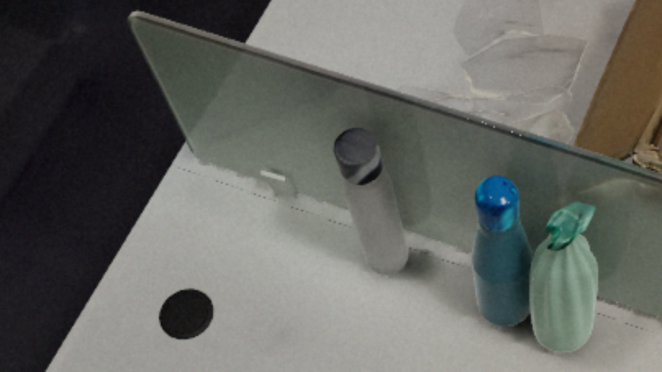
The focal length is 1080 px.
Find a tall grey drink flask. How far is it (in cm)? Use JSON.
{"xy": [369, 215], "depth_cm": 127.3}
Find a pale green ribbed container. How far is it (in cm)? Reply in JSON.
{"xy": [571, 310], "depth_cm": 122.4}
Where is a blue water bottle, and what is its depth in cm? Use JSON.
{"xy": [505, 266], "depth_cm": 122.5}
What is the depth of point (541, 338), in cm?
132.4
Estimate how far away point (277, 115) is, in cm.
129.7
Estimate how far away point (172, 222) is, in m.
1.482
